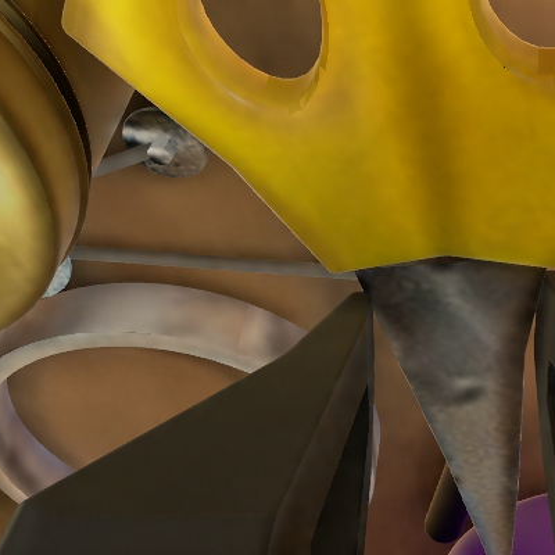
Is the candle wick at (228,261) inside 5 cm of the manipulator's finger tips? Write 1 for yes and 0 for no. 0
